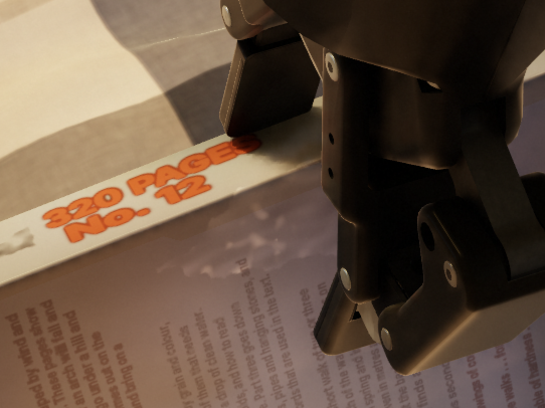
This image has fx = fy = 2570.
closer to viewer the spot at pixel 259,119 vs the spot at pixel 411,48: the spot at pixel 411,48
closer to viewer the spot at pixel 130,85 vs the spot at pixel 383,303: the spot at pixel 383,303
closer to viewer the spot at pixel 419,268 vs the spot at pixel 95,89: the spot at pixel 419,268
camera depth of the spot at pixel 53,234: 588 mm
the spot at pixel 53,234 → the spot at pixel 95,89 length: 211 mm
